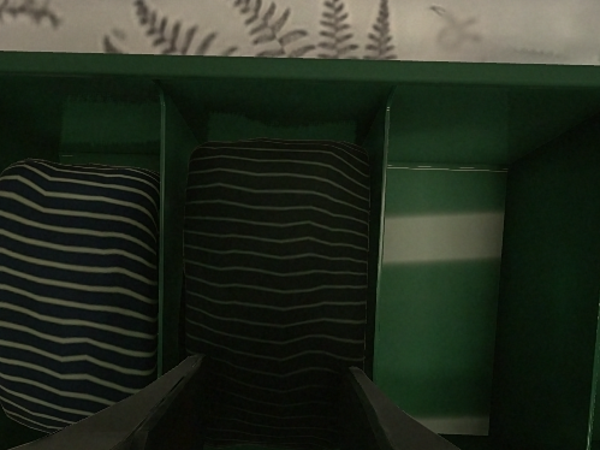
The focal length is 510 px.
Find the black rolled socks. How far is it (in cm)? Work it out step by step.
Position in the image: (312, 209)
Edges: (267, 447), (278, 138)
Apparent size = √((278 − 267)² + (447 − 138)²) = 309 px
Real size ≈ 9.0 cm
Distance = focal length × real size ÷ apparent size = 510 × 9.0 ÷ 309 = 14.9 cm
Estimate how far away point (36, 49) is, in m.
0.203
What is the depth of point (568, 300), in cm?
15.2
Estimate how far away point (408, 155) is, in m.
0.190
